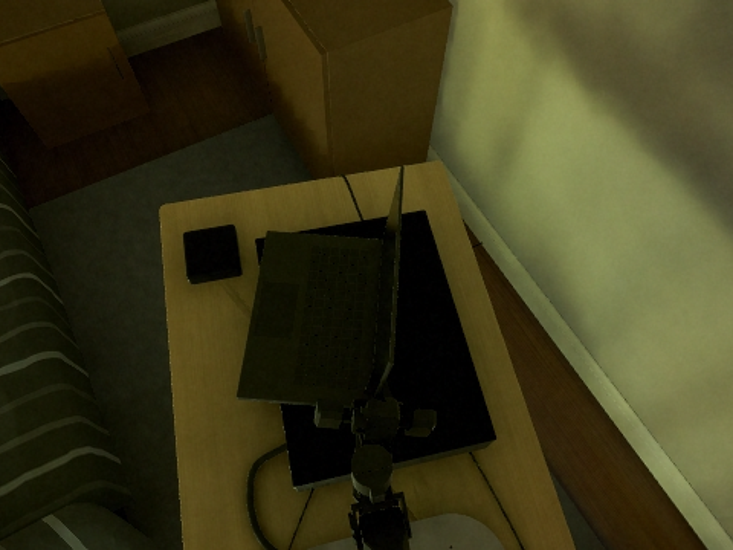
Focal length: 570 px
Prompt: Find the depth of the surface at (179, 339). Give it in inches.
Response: 44.8

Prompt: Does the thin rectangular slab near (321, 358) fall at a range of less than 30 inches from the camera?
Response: no

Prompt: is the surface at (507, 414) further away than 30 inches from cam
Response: yes

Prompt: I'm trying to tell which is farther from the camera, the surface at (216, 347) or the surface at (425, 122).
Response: surface at (425, 122)

